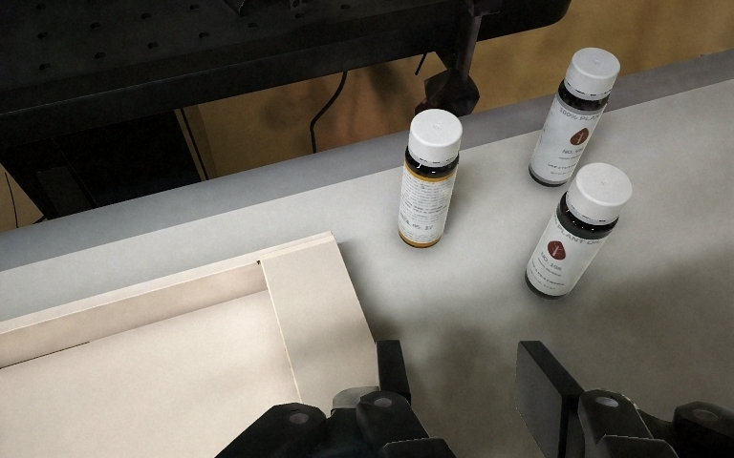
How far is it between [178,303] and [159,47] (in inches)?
6.42

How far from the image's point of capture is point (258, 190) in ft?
1.015

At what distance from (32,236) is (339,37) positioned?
0.699 ft

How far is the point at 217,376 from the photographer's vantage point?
0.791ft

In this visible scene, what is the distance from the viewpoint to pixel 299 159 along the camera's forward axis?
1.086 ft

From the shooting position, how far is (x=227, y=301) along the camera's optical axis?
0.262 m

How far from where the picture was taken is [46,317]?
0.754ft

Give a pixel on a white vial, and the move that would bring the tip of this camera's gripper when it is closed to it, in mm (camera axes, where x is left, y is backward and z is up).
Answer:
(420, 183), offset (4, -72, 64)

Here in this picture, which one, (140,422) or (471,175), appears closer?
(140,422)

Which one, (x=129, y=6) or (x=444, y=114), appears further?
(x=129, y=6)

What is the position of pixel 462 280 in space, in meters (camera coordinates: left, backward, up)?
(-0.048, -0.275, -0.026)

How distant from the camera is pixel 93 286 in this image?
0.271m

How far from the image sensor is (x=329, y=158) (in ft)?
1.077

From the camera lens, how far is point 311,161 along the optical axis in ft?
1.075

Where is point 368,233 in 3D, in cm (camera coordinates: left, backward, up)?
(-0.1, -29.0, -0.2)

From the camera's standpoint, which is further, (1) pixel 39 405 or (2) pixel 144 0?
(2) pixel 144 0

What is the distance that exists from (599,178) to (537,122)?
137 millimetres

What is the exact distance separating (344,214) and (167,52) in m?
0.143
